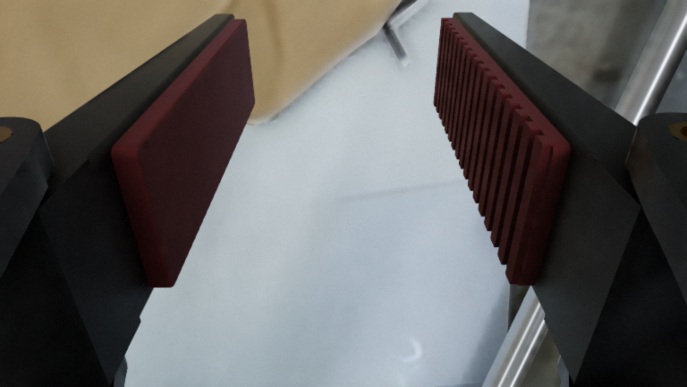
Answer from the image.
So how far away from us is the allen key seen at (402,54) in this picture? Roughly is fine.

24 cm.

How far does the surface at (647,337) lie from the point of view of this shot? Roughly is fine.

5 cm.

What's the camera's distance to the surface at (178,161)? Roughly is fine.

7 cm.

